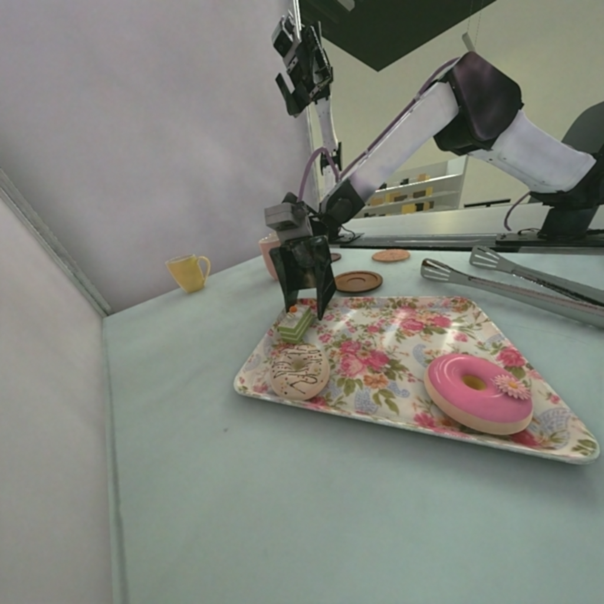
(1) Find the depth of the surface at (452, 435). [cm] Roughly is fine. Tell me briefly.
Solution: Close to 14cm.
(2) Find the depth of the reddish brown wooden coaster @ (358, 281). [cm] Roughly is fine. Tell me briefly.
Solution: Close to 43cm.
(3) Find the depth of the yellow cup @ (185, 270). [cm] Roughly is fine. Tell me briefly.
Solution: Close to 54cm.
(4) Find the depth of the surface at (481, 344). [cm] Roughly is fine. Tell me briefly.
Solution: Close to 22cm.
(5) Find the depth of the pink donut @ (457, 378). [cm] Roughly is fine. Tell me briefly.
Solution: Close to 16cm.
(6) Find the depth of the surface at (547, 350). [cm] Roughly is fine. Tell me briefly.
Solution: Close to 20cm.
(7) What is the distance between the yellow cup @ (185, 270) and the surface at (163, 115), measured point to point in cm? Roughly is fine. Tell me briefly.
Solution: They're about 49cm apart.
